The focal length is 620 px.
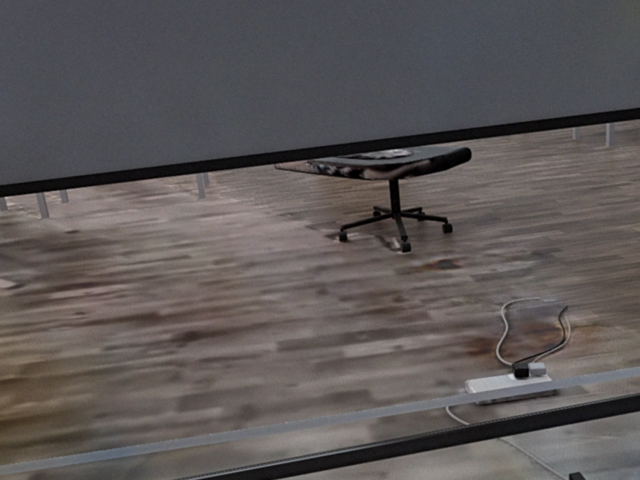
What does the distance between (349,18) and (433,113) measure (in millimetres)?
152

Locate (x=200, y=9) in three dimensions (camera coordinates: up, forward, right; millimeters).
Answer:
(262, 713, -136)

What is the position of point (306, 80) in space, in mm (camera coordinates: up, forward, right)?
(189, 745, -16)

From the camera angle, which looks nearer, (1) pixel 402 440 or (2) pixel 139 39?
(2) pixel 139 39

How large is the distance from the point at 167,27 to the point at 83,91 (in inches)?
4.82

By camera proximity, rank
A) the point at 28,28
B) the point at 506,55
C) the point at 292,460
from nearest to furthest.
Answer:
the point at 28,28 → the point at 506,55 → the point at 292,460

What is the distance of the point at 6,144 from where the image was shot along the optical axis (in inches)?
28.75

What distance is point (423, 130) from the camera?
2.541ft

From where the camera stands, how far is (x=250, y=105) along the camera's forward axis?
0.746m

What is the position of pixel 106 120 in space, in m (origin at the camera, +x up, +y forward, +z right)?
(0.141, 0.734, -0.251)

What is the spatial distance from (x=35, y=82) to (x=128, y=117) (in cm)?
10.9

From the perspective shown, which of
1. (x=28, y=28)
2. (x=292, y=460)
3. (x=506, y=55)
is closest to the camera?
(x=28, y=28)

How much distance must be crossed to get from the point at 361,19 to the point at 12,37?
0.396m

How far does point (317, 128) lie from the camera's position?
2.497 ft

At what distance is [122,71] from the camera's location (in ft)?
2.369

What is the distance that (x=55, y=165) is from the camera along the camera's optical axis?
74.2 centimetres

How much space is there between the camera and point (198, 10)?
2.339 ft

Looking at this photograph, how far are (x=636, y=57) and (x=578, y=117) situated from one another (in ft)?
0.325

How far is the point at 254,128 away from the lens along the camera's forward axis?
754mm

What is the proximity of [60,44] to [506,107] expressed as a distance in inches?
20.96

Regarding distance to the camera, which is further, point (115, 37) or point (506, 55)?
point (506, 55)

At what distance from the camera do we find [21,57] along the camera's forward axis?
0.707m
